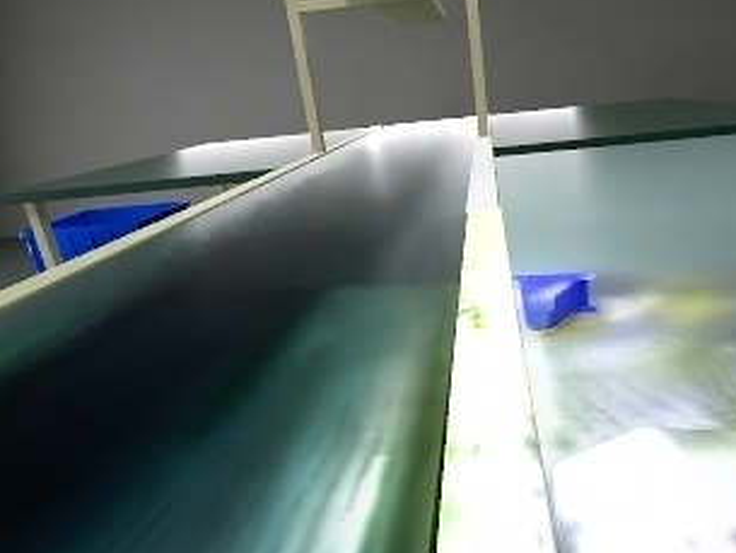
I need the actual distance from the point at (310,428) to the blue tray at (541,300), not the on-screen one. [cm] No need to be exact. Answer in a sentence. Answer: My estimate is 15 cm.
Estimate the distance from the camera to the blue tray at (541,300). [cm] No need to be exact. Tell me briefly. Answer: Somewhere near 31 cm.
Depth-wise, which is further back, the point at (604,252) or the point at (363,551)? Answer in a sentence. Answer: The point at (604,252), it's more distant.
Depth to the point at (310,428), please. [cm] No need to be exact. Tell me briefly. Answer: Roughly 28 cm.
